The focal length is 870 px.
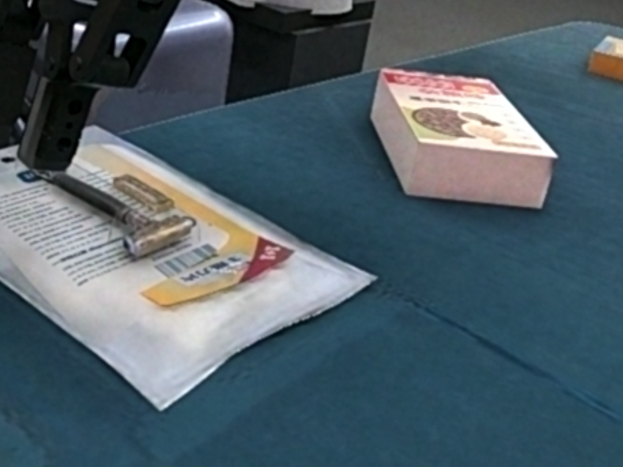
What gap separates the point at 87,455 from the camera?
34.6 cm

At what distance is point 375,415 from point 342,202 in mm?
215

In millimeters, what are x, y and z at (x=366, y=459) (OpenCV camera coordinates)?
(22, 94, 373)

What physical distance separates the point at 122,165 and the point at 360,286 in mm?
181

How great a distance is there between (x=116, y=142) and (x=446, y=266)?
24.4 cm

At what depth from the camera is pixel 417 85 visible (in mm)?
706

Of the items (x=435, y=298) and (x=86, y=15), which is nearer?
(x=86, y=15)

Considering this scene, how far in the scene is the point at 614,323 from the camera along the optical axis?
1.663 ft

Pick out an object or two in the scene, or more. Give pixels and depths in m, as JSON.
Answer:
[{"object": "razor blister pack", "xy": [143, 213], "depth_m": 0.479}]

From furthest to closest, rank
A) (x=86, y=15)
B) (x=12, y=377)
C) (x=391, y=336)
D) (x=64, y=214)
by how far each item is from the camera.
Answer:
1. (x=64, y=214)
2. (x=391, y=336)
3. (x=12, y=377)
4. (x=86, y=15)

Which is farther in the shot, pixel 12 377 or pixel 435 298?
pixel 435 298

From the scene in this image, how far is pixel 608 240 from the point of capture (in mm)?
604

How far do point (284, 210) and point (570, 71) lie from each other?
54.6 centimetres

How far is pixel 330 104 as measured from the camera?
0.757 m

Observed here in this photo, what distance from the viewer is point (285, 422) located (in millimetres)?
384

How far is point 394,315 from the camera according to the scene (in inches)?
18.69

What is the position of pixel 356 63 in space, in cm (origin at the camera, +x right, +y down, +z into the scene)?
(5.5, -21.0, 106.1)

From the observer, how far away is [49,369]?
386 mm
